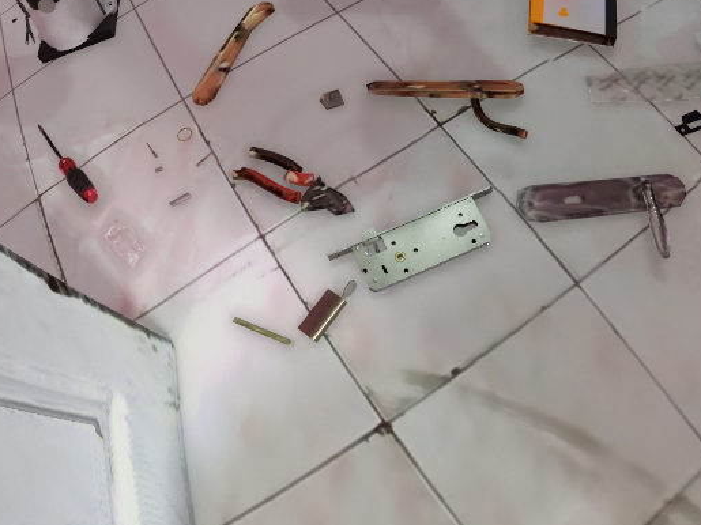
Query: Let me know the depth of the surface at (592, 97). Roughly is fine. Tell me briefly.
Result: Depth: 76cm.
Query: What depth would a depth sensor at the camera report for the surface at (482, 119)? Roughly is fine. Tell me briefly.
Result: Its depth is about 76cm.
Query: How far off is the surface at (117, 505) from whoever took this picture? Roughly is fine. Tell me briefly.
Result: 49cm.
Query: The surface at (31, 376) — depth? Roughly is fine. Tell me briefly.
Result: 41cm from the camera.
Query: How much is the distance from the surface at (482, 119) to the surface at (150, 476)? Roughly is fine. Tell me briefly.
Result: About 64cm.
